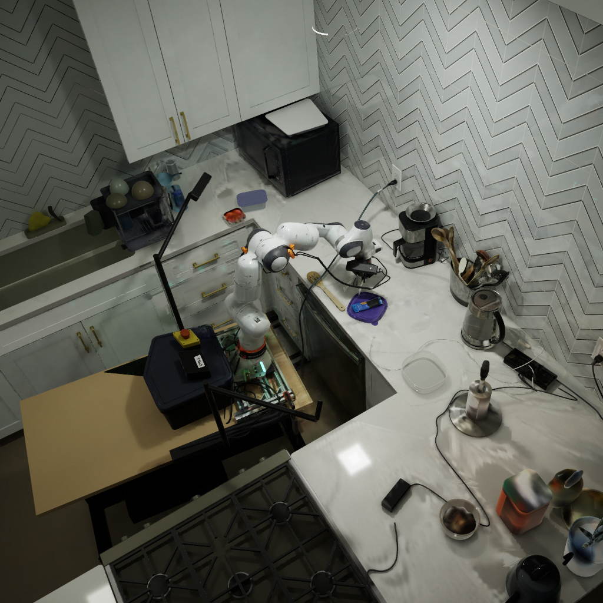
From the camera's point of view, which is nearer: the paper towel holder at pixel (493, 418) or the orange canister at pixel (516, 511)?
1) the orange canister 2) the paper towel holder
1
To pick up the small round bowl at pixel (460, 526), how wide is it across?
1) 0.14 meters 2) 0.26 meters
1
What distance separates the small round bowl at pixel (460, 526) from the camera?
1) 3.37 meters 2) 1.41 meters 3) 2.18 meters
3
